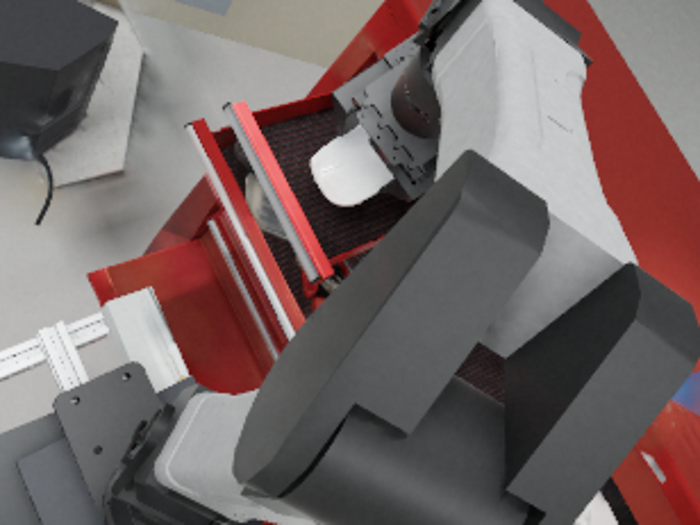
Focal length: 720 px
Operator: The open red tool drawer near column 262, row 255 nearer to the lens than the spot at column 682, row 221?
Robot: yes
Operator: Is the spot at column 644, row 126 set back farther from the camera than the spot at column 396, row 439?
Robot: yes
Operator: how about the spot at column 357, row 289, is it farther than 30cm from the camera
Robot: no
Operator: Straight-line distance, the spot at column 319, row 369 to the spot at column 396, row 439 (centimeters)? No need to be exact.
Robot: About 3cm.
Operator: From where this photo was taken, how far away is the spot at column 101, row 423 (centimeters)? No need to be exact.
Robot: Estimated at 55cm.
